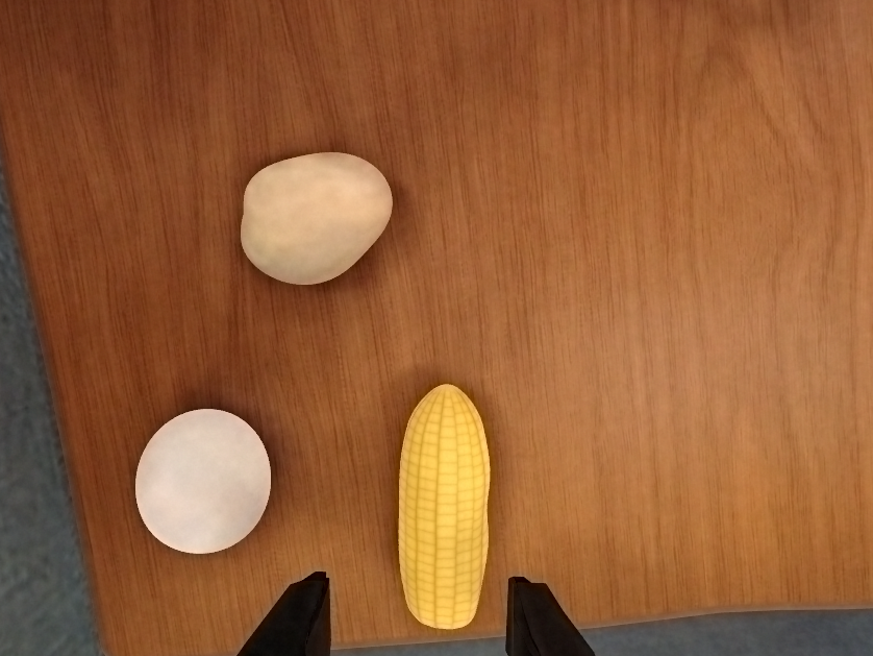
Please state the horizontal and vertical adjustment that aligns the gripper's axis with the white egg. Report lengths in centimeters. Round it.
7 to the left, 4 up

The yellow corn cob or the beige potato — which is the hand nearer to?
yellow corn cob

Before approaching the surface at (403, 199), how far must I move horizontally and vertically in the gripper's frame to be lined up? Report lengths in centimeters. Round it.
1 to the left, 13 up

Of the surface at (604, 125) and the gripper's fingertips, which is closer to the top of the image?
the surface at (604, 125)

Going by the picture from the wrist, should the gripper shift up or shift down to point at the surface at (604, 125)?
up

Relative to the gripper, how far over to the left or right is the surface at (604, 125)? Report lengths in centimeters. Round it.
7 to the right

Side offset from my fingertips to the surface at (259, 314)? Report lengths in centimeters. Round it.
6 to the left

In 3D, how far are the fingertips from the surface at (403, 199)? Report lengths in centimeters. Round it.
14

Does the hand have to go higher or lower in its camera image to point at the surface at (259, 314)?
up

